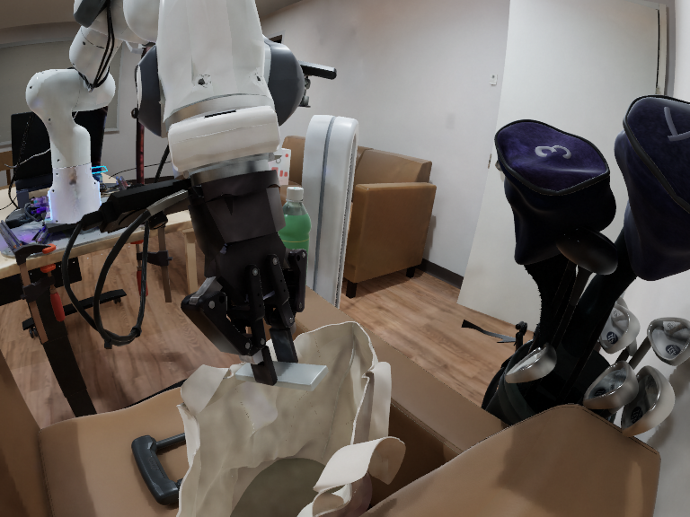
**Is the separation between the iron club at pixel (672,330) and the camera under 11 cm? (Y/N)**
N

**I'd like the distance from the camera to the wood club at pixel (597,249). Reply in plain English.**
Somewhere near 20.7 cm.

**What's the range from the camera to the golf equipment at pixel (572,375)? Reply in plain English.**
Its depth is about 33.3 cm.

**How much greater is the camera distance to pixel (558,368) than to pixel (113,230)? Reply in plain English.**
It's 21.5 cm farther away.

**Which is closer: pixel (625,358), pixel (198,33)? Reply in plain English.**
Pixel (198,33) is nearer.

**Length of the straight line joining the wood club at pixel (597,249) and the golf equipment at pixel (572,375)? Reply in plain English.**
That's roughly 21.2 cm.

